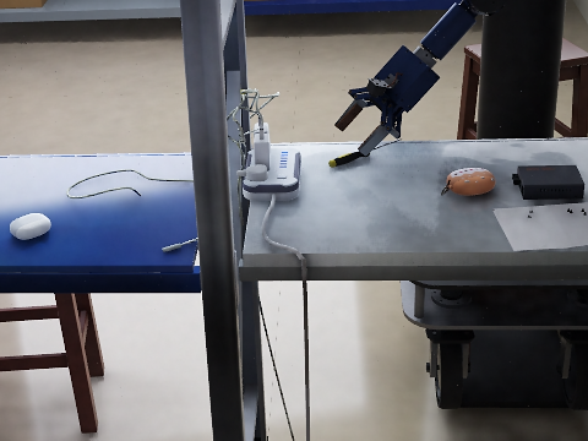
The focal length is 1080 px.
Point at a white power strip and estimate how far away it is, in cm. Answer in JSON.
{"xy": [279, 181], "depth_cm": 178.8}
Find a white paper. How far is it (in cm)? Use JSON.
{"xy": [567, 227], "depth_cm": 166.1}
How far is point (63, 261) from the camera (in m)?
1.690
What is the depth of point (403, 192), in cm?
179.4
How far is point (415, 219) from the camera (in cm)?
171.2
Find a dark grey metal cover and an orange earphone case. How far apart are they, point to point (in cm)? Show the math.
Dark grey metal cover: at (550, 177), depth: about 175.6 cm
Orange earphone case: at (464, 185), depth: about 175.3 cm
Offset across the image: about 14.0 cm
Depth offset = 175.6 - 175.3 = 0.3 cm
Straight-line distance = sqrt(offset across the image^2 + depth offset^2) = sqrt(14.0^2 + 0.3^2) = 14.0 cm
